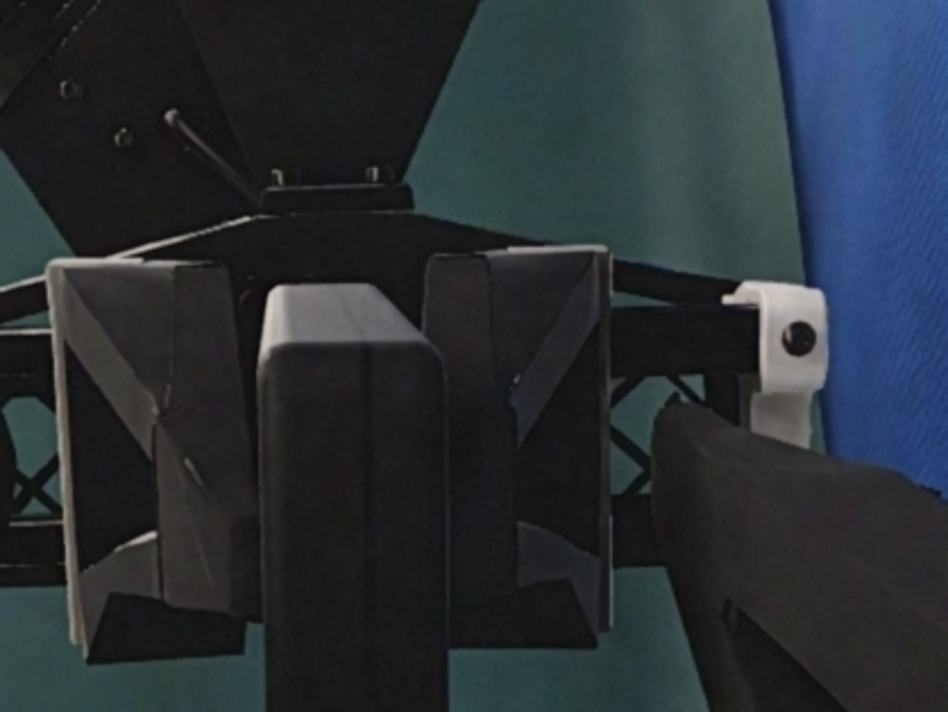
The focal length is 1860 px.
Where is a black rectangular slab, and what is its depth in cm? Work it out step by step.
Position in the image: (359, 563)
Endpoints: (263, 627), (448, 624)
Apparent size = sqrt((448 - 263)^2 + (627 - 624)^2) = 185 px
Actual size ≈ 1.4 cm
Depth = focal length * actual size / apparent size = 1860 * 1.4 / 185 = 14.1 cm
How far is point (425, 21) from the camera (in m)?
0.332
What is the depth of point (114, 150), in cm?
40.5
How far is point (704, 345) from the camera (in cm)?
28.7
